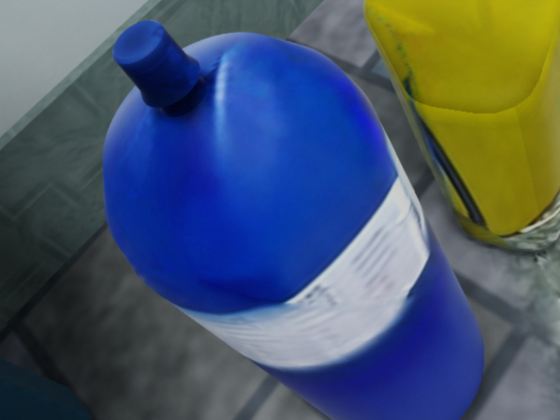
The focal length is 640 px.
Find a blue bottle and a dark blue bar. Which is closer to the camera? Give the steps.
Blue bottle: pixel (222, 188), depth ≈ 20.0 cm
Dark blue bar: pixel (8, 402), depth ≈ 42.2 cm
Compare the depths: 20.0 < 42.2
Closer to the camera: blue bottle
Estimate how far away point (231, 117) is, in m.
0.21
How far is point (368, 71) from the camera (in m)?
0.58
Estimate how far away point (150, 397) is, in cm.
47.2
